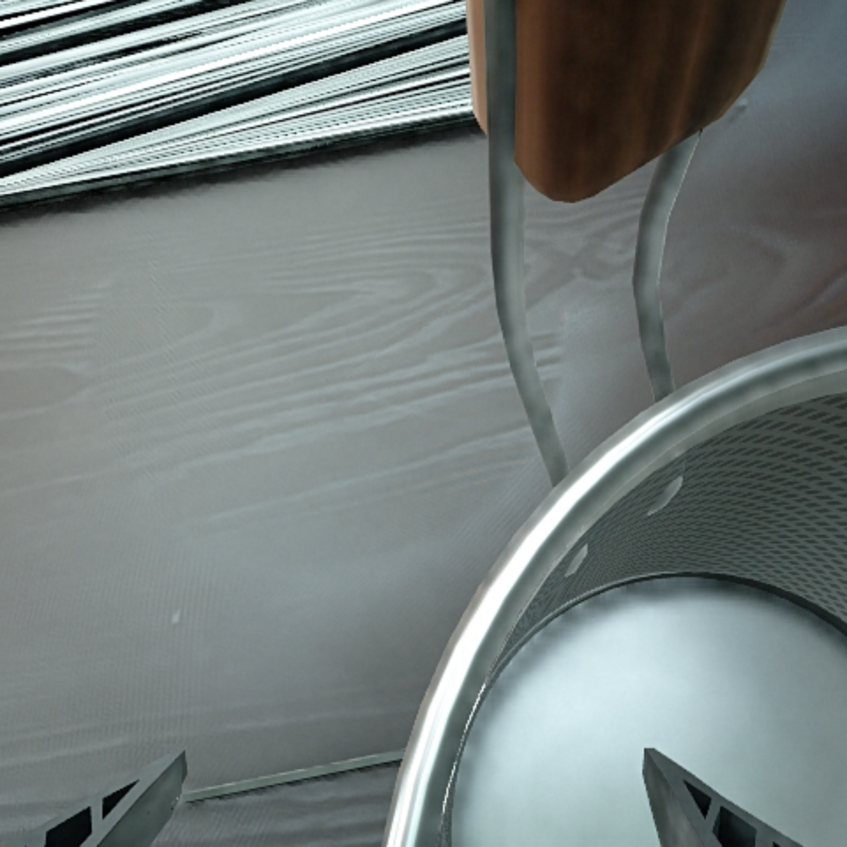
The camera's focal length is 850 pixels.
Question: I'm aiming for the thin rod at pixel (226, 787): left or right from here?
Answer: left

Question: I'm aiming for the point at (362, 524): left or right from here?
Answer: left

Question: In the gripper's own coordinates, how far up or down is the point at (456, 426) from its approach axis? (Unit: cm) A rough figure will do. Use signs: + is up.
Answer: -2

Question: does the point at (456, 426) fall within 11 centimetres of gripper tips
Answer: No

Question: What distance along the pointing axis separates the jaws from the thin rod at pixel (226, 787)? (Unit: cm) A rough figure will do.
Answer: 14

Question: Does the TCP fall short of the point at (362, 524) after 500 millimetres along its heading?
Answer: No

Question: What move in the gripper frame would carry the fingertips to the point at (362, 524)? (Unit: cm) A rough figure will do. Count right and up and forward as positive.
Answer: [-3, -5, 20]

